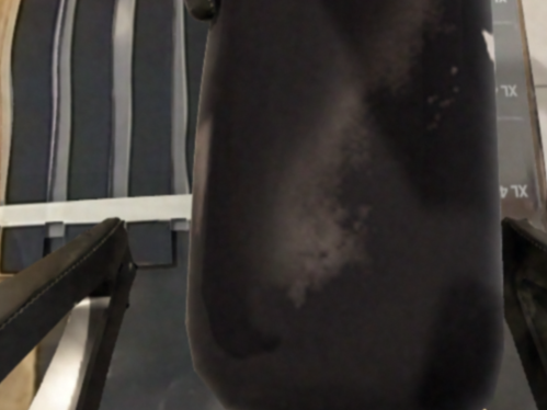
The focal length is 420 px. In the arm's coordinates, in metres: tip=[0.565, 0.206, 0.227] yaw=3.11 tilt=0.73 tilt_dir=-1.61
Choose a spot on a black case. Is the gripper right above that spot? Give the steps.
Black case: pixel (323, 3)
Going straight down, the gripper lands at: (291, 232)
Offset right in the image ≈ 0.002 m
Offset up in the image ≈ 0.046 m
Image right, in the arm's axes = (cos(yaw), sin(yaw)) = (cos(3.11), sin(3.11)) = (-1.000, 0.032)
Image up, in the arm's axes = (-sin(yaw), cos(yaw)) = (-0.032, -1.000)
Move = offset right × image right + offset up × image up = 0.002 × (-1.000, 0.032) + 0.046 × (-0.032, -1.000) = (-0.003, -0.046) m
New position = tip + move = (0.565, 0.206) + (-0.003, -0.046) = (0.562, 0.160) m
Length of the move = √((-0.003)² + (-0.046)²) = 0.046 m
Lined up (within 0.02 m)? 0.046 ≥ 0.02, so no
